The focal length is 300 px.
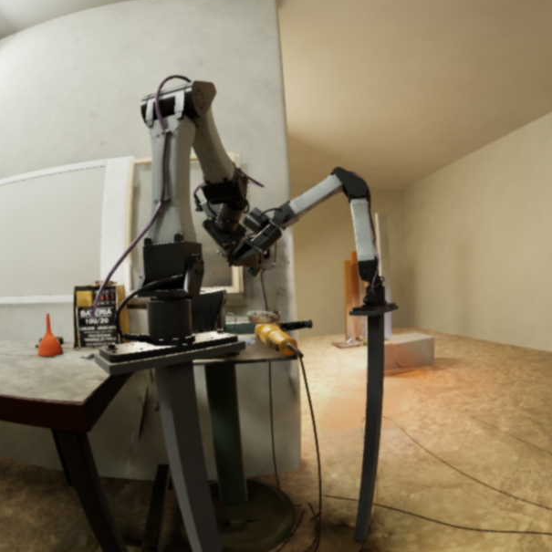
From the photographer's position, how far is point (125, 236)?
50.99 inches

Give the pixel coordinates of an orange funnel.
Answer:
[51,348]

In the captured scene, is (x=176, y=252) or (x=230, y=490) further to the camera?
(x=230, y=490)

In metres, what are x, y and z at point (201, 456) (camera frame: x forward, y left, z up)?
(0.385, 0.113, -0.273)

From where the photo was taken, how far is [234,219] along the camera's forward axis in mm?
712

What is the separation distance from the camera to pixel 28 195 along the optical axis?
48.79 inches

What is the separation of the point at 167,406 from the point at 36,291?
4.667 feet

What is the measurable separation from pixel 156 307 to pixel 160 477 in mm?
1291

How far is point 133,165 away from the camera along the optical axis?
1.32 metres

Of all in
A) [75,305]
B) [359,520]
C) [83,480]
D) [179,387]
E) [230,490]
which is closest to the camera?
[179,387]

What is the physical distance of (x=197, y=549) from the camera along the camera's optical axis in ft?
1.19

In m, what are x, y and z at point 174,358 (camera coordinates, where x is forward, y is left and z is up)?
(0.354, 0.128, -0.104)

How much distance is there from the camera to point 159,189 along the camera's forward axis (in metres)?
0.39

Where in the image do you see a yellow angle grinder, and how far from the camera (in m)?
(264,329), 0.888 m

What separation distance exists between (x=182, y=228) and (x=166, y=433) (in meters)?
0.30

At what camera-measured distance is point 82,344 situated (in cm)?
106.6

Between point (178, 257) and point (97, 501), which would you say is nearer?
point (178, 257)

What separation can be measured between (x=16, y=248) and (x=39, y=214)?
238 mm

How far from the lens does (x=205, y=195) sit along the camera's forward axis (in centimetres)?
65.0
